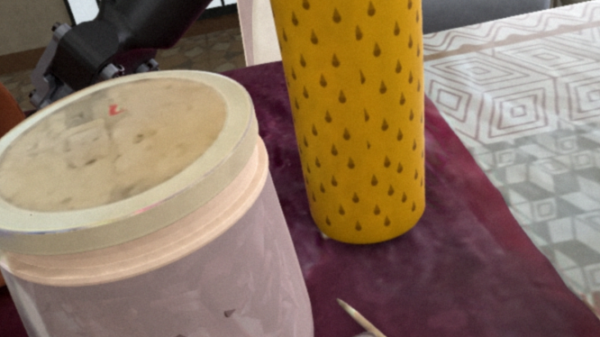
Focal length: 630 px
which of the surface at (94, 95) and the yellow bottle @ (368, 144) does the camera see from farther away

The yellow bottle @ (368, 144).

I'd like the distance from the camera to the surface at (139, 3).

Roughly 33.6 cm.

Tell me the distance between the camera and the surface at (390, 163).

Roughly 29.7 cm.

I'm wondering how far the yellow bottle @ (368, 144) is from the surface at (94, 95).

Roughly 12.1 cm.

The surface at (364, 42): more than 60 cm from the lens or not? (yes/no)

No.

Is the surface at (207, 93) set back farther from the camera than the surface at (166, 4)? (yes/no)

No.

